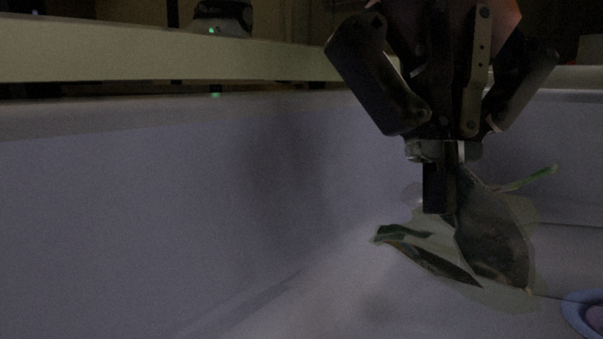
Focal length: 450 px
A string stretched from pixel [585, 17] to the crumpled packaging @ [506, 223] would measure 142.8 cm.
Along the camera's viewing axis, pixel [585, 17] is 131.8 cm out.
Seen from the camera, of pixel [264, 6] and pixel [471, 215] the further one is pixel [264, 6].
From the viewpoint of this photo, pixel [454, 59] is 22.7 cm away.
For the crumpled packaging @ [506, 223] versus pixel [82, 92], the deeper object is pixel [82, 92].
